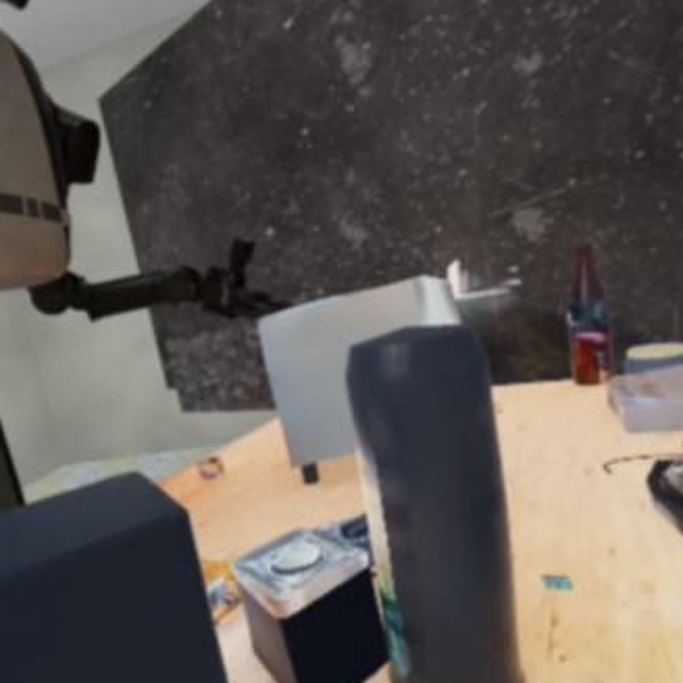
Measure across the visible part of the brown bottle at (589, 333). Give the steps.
Actual size ≈ 23.3 cm
Edge pixels: (582, 245), (594, 384)
Size in the image = √((594 - 582)² + (384 - 245)²) = 140 px
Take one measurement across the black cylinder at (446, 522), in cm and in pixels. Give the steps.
Actual size ≈ 6.9 cm
Edge pixels: (370, 533), (507, 514)
Size in the image = √((507 - 370)² + (533 - 514)²) = 138 px
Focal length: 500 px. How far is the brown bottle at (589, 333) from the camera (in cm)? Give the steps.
Distance from the camera = focal length · actual size / size in the image = 500 · 23.3 / 140 = 83.2 cm
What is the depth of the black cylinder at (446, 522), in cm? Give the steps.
Distance from the camera = focal length · actual size / size in the image = 500 · 6.9 / 138 = 25.0 cm
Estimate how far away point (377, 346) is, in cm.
23.5
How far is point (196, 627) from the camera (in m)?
0.156
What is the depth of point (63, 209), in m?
0.749
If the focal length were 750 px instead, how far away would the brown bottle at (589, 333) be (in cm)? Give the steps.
Distance from the camera = focal length · actual size / size in the image = 750 · 23.3 / 140 = 124.8 cm
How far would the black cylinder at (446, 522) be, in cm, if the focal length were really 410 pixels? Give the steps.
Distance from the camera = focal length · actual size / size in the image = 410 · 6.9 / 138 = 20.5 cm
